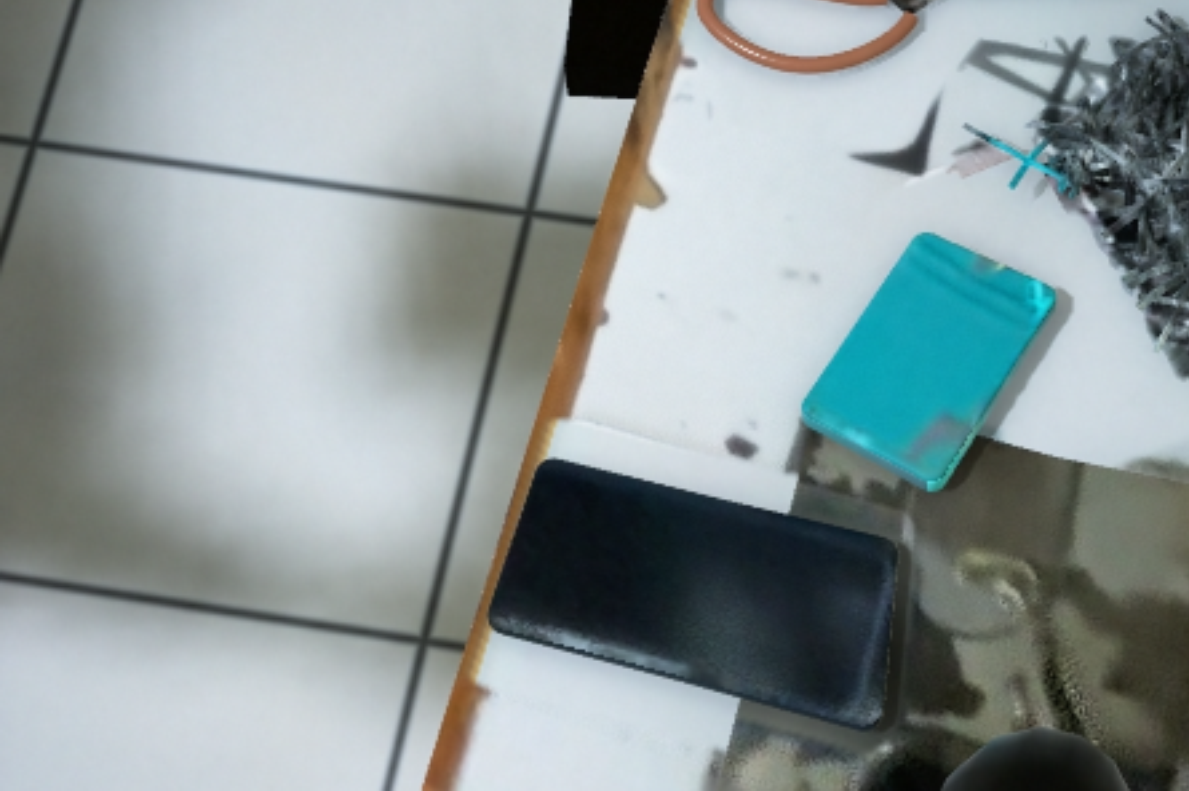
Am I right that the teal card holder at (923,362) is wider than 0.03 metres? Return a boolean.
true
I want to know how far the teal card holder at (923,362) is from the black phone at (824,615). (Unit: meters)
0.13
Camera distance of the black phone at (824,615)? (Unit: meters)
2.02
